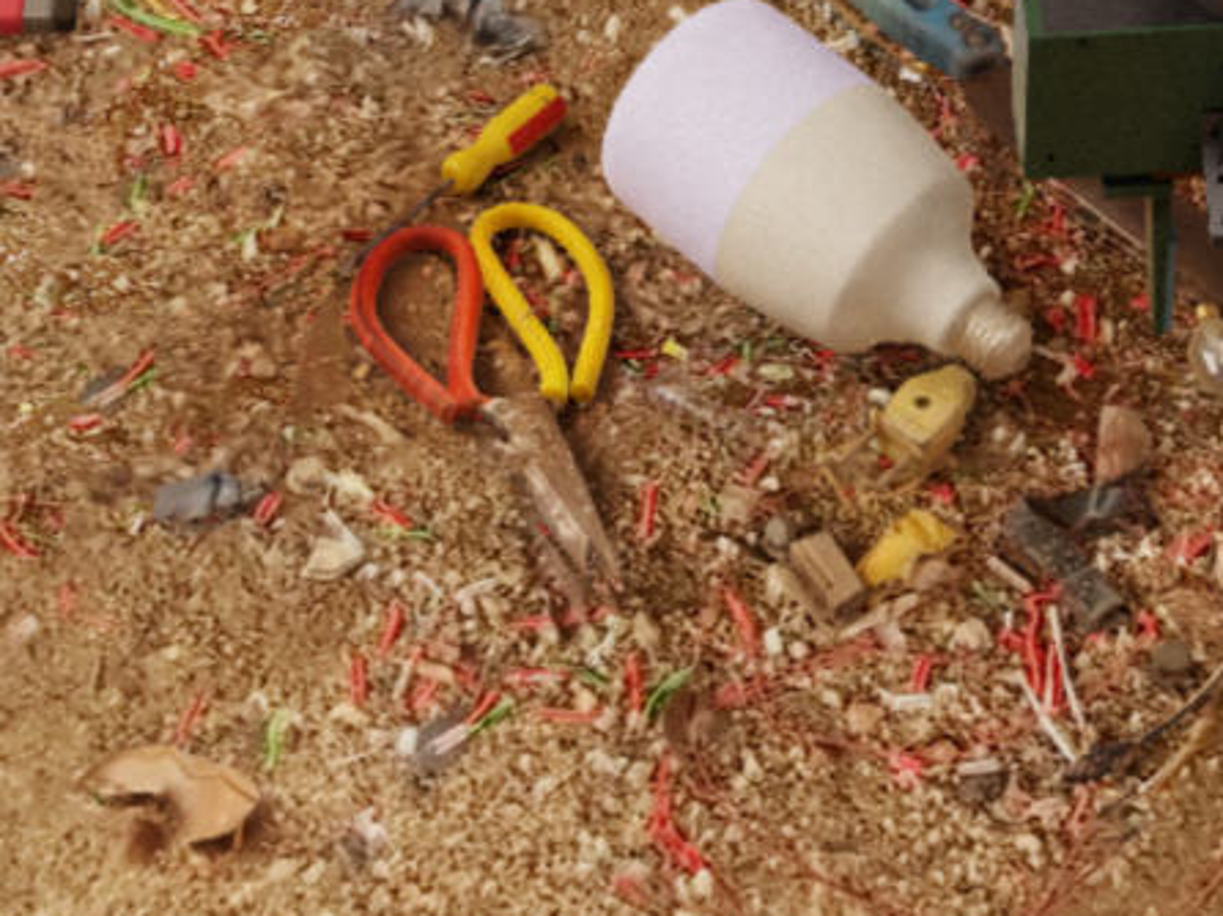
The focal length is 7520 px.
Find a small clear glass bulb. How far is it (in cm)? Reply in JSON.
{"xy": [1207, 344], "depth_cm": 278.5}
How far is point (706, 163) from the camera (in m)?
2.779
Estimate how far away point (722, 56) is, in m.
2.789
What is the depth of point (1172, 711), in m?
2.683
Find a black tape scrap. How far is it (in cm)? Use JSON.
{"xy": [1051, 547], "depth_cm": 273.4}
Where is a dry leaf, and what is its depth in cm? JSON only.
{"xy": [185, 782], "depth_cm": 267.0}
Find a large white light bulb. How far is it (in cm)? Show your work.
Pixel: (845, 215)
Edge pixels: (640, 66), (1027, 356)
Apparent span = √((1027 − 640)² + (356 − 66)²) = 484 px
Physical span ≈ 18.0 cm
Distance = focal length × physical span ÷ apparent span = 7520 × 18.0 ÷ 484 = 279.7 cm
